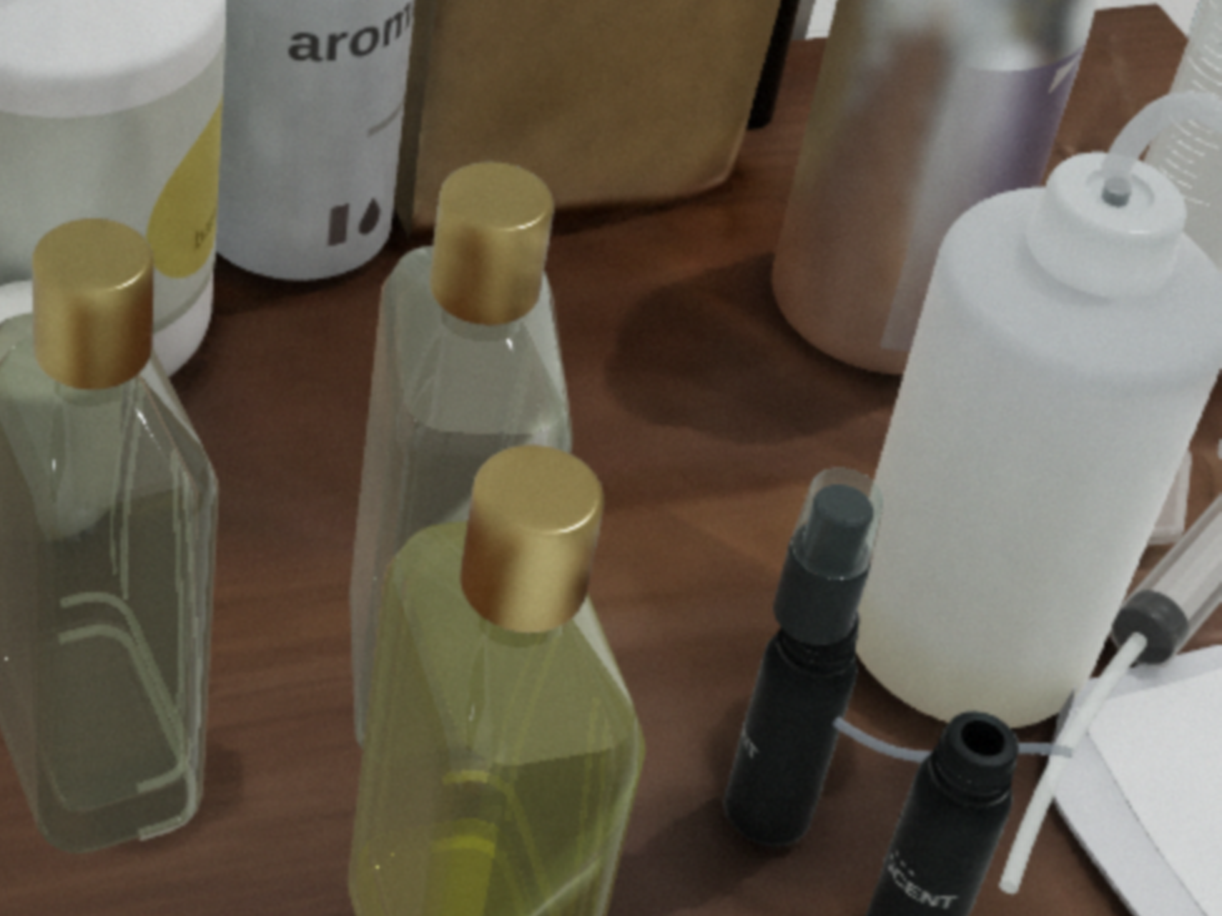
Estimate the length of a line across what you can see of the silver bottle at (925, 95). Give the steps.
Actual size ≈ 7.3 cm
Endpoints: (820, 70), (1058, 128)
Size in pixels = √((1058 - 820)² + (128 - 70)²) = 245 px
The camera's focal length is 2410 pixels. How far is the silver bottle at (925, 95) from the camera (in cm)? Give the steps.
Depth = focal length · actual size / size in pixels = 2410 · 7.3 / 245 = 71.8 cm
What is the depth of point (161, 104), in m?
0.672
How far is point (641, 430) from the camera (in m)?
0.751
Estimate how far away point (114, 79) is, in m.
0.657
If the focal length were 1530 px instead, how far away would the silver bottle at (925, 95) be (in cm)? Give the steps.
Depth = focal length · actual size / size in pixels = 1530 · 7.3 / 245 = 45.6 cm
